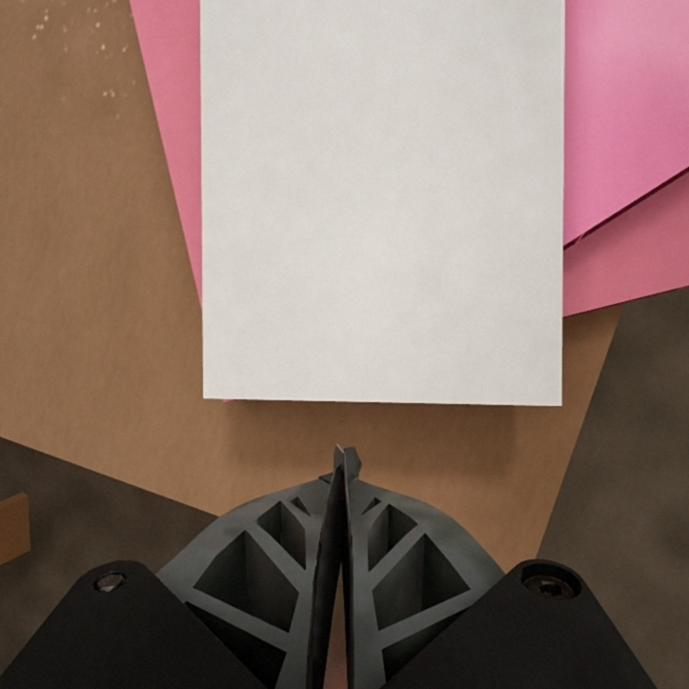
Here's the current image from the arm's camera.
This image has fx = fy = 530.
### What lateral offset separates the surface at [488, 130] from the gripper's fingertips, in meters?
0.042 m right

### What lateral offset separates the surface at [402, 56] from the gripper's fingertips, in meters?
0.020 m right

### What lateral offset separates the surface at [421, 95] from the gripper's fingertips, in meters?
0.025 m right

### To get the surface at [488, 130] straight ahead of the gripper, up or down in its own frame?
up

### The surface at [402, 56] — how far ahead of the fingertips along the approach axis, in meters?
0.049 m

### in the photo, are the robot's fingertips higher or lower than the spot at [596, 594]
higher

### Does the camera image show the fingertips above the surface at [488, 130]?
no

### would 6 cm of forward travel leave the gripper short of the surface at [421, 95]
no

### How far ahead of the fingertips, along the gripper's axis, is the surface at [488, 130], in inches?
1.5 in

